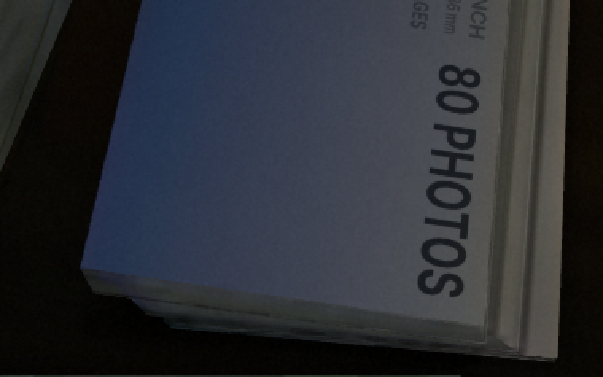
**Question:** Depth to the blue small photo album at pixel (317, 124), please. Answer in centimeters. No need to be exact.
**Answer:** 45 cm

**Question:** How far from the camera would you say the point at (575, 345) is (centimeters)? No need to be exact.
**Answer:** 44 cm

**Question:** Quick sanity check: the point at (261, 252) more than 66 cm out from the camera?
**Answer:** no

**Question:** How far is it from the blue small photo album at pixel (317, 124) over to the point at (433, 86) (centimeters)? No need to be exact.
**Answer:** 4 cm

